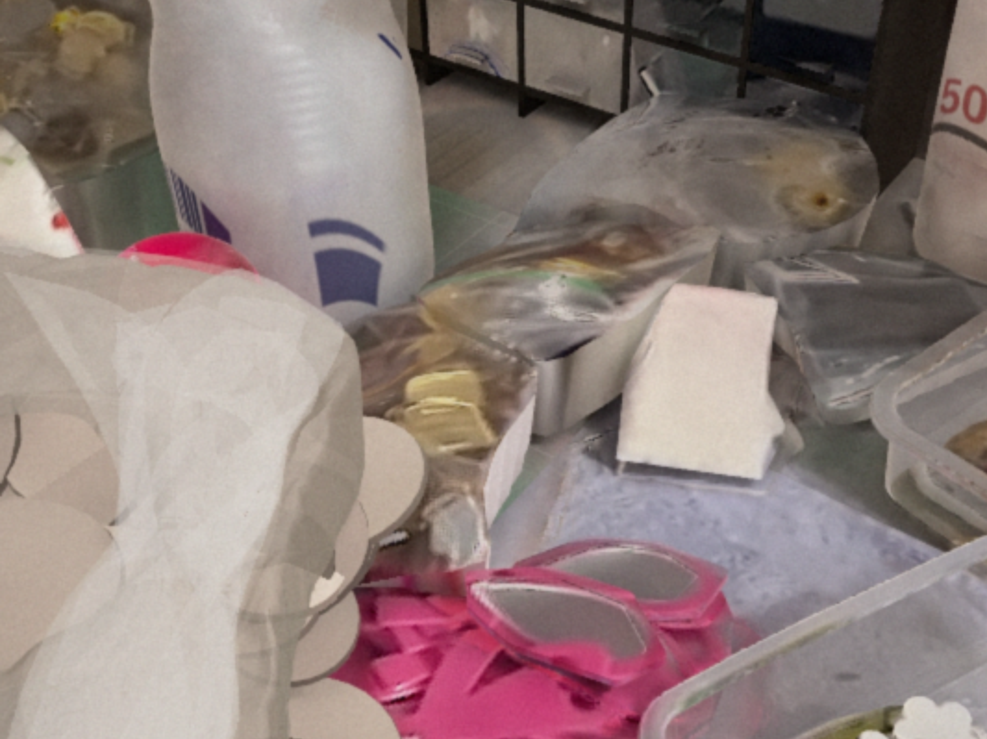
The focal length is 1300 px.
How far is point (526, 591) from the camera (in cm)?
31.8
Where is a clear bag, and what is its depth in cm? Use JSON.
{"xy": [684, 173], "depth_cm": 46.7}
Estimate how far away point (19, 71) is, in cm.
45.8
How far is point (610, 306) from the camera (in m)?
0.402
